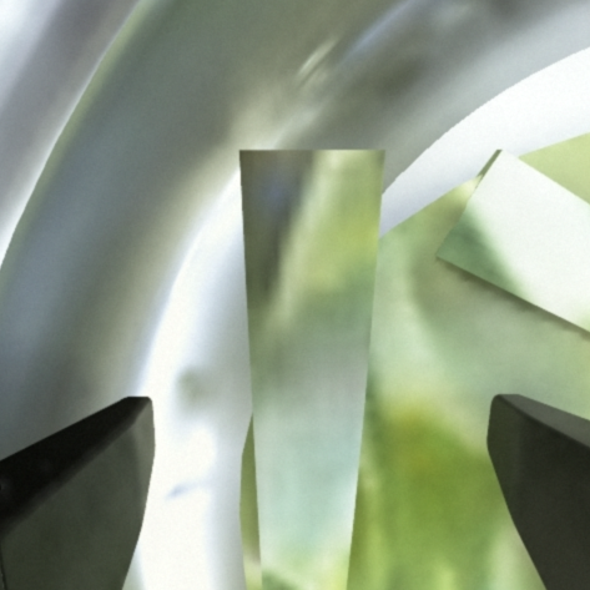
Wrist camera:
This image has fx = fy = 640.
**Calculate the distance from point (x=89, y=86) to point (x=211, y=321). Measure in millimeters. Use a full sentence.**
Point (x=211, y=321) lies at a distance from point (x=89, y=86) of about 81 millimeters.

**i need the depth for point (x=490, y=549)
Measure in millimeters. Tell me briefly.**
The depth at point (x=490, y=549) is 134 millimeters.

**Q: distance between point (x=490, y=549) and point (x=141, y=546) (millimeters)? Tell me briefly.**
As the crow flies, point (x=490, y=549) to point (x=141, y=546) is 76 millimeters.

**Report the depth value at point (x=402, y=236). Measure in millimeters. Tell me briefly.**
Point (x=402, y=236) has a depth from the camera of 123 millimeters.

